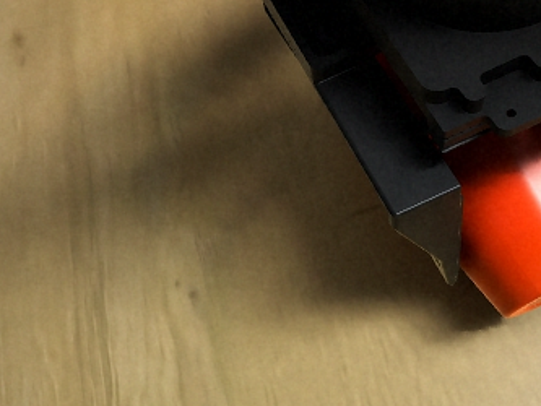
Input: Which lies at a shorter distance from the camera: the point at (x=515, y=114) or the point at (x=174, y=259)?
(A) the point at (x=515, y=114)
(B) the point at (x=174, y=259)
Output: A
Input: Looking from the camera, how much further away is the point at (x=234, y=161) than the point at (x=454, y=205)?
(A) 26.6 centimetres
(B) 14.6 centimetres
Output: B
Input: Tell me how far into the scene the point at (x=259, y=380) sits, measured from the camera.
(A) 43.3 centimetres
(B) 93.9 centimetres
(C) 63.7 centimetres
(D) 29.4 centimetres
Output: D
